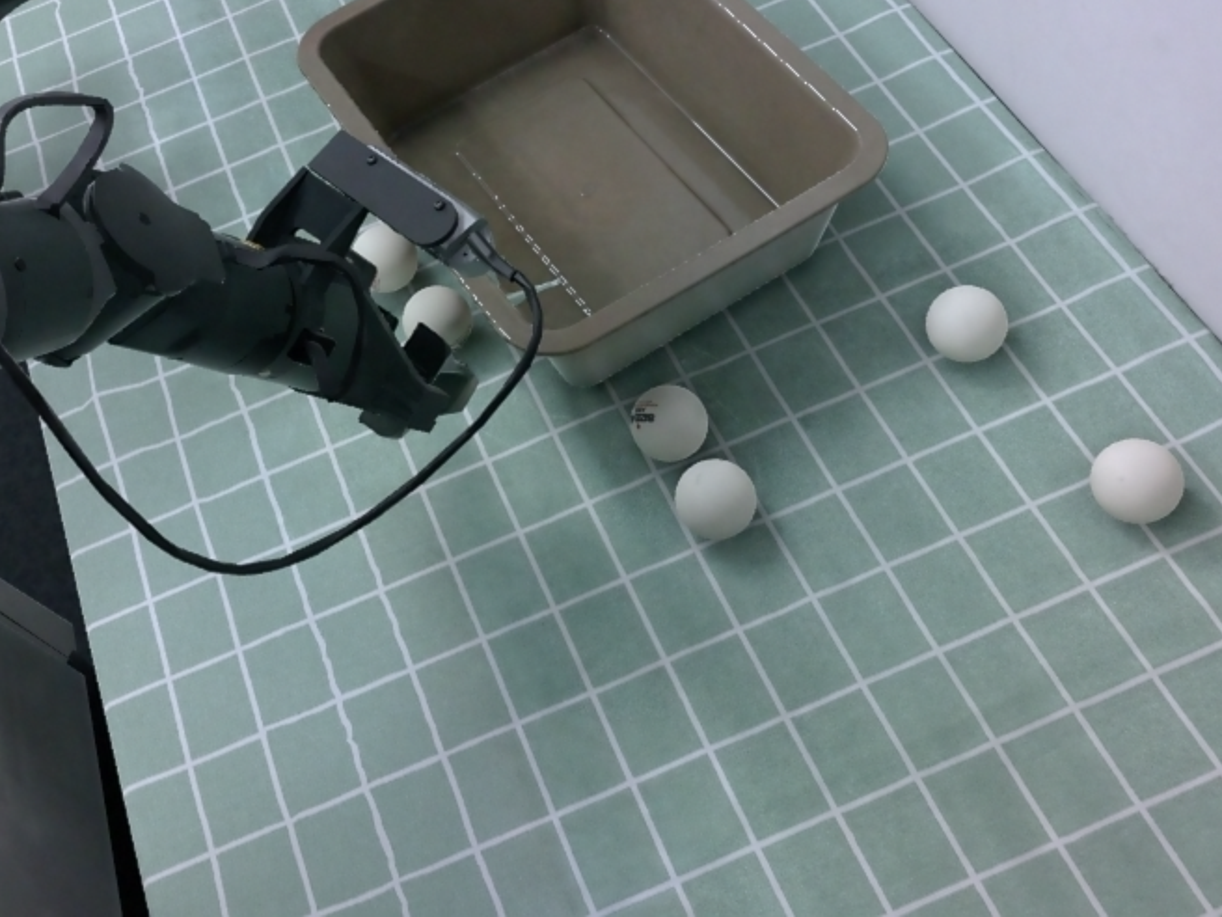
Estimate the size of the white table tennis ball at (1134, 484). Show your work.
Real size ≈ 4.0 cm
Opposite edges: (1117, 519), (1155, 443)
Size in the image = √((1155 - 1117)² + (519 - 443)²) = 85 px
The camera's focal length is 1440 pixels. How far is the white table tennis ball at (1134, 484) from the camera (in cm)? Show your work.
Depth = focal length · real size / size in the image = 1440 · 4.0 / 85 = 67.8 cm
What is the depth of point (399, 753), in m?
0.704
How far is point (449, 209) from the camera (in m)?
0.604
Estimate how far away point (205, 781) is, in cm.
71.6
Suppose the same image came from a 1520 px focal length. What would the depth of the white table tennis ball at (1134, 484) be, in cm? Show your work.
Depth = focal length · real size / size in the image = 1520 · 4.0 / 85 = 71.5 cm
